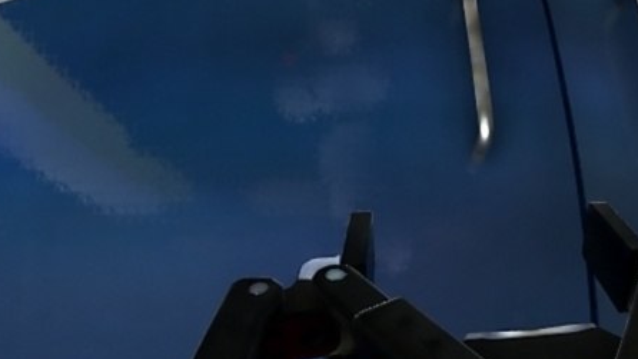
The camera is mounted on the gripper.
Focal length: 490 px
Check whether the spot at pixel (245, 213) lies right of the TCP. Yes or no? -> no
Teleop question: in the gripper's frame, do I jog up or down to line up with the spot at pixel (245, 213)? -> down
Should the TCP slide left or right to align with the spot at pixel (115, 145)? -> left
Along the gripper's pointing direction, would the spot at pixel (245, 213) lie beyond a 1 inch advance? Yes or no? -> yes
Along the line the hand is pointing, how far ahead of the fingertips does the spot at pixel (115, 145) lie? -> roughly 8.7 centimetres
